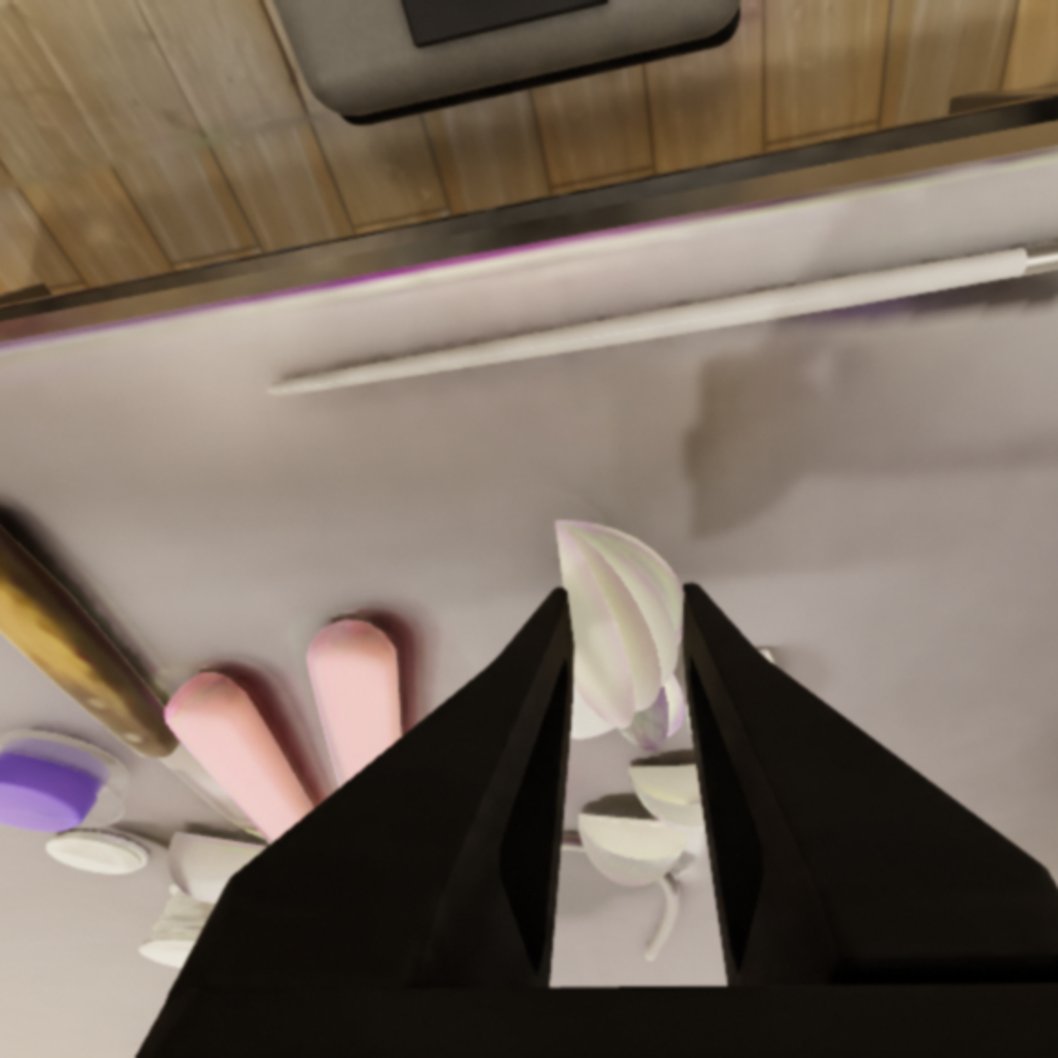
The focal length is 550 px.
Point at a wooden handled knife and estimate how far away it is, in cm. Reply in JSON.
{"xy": [56, 645], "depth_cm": 16.7}
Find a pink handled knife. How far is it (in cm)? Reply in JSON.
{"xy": [199, 719], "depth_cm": 18.2}
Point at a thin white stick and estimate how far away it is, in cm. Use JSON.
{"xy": [686, 315], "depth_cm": 11.5}
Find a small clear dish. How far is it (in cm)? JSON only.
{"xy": [35, 742], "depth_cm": 20.8}
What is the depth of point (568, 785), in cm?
24.2
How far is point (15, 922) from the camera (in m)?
0.346
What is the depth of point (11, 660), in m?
0.191
